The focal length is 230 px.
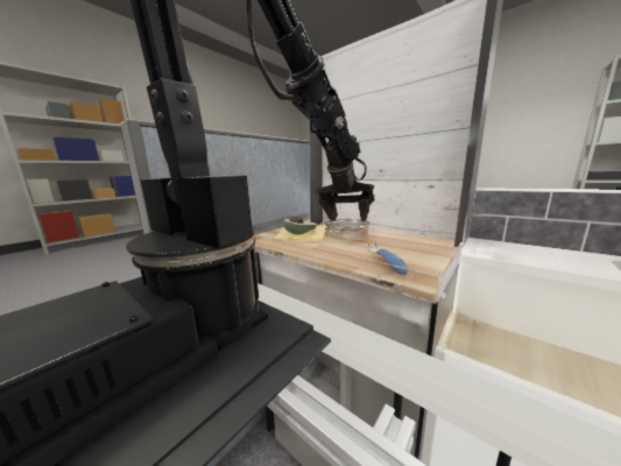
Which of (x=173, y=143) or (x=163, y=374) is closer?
(x=163, y=374)

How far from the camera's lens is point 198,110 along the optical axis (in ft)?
0.562

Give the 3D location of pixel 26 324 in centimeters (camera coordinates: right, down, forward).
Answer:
(-17.0, 5.5, 13.3)

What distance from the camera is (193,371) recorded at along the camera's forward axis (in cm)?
15.8

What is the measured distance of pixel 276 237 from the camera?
506 mm

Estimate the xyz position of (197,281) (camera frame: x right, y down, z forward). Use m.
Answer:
(-0.081, 0.035, 0.164)

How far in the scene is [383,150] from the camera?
0.522 metres

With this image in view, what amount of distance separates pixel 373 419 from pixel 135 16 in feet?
1.869

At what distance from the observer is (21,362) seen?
0.105m

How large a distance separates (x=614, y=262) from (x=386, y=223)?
340 mm

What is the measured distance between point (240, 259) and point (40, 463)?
0.137 metres

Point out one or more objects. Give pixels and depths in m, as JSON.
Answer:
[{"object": "silver metal pot", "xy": [358, 232], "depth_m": 0.479}, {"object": "avocado", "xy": [294, 225], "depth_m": 0.489}, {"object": "fork", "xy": [395, 260], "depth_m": 0.335}]

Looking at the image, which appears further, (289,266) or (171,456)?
(289,266)

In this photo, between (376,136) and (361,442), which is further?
(376,136)

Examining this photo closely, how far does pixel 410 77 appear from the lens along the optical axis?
1.515 ft

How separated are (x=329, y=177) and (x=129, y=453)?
1.922ft

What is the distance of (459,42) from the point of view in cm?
40.5

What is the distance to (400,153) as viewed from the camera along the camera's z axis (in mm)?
503
